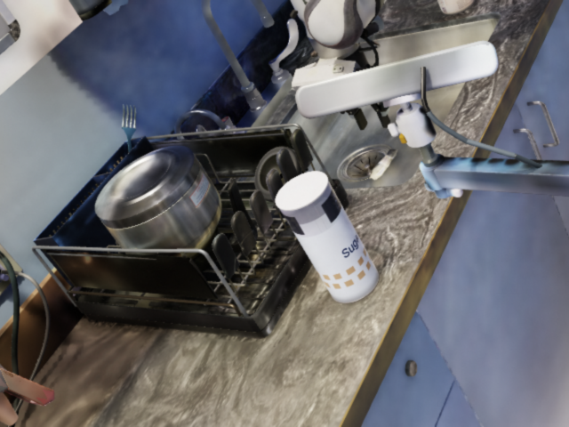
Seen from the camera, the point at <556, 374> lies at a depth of one hundred fifty centimetres.
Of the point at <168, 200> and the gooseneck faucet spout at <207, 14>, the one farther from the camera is the gooseneck faucet spout at <207, 14>.
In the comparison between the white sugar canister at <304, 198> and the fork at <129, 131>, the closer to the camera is the white sugar canister.
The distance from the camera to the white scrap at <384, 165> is one hundred sixty-two centimetres.
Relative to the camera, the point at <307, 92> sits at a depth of seventy-one centimetres.
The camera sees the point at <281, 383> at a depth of one hundred six centimetres.
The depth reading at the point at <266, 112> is one hundred sixty-eight centimetres.
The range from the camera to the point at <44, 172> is one hundred thirty-seven centimetres.
